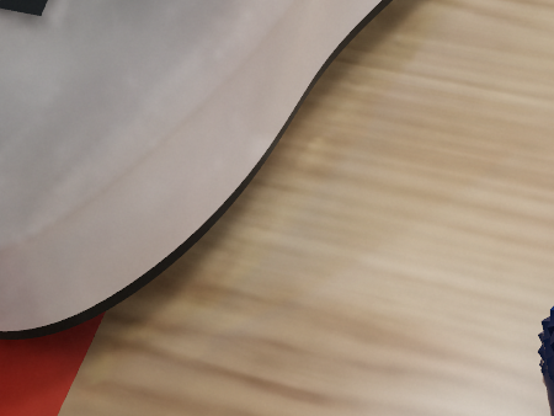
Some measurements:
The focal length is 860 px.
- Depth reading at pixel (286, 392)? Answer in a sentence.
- Measured from the camera, pixel (286, 392) is 15.5 cm away.
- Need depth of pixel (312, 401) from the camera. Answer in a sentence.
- Seen from the camera, pixel (312, 401) lies at a depth of 15.4 cm.
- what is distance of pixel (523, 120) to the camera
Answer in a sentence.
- The camera sees pixel (523, 120) at a depth of 19.2 cm.
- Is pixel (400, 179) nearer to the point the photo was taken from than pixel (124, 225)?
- No
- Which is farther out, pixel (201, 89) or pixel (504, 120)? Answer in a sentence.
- Between pixel (201, 89) and pixel (504, 120), the greater distance from the camera belongs to pixel (504, 120).
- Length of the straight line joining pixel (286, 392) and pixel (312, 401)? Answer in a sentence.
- The straight-line distance between pixel (286, 392) and pixel (312, 401) is 0.5 cm.
